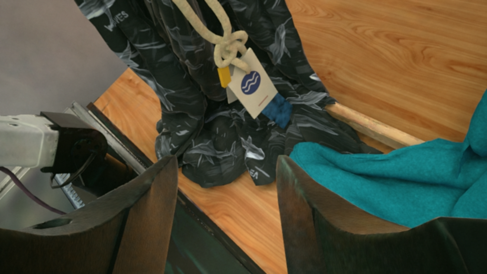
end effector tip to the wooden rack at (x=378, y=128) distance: 0.30 metres
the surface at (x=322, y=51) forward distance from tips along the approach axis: 0.36 metres
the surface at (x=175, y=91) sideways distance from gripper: 0.08 metres to the left
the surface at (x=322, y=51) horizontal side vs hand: Right
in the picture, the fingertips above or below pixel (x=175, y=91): Below
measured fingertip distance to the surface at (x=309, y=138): 0.33 metres
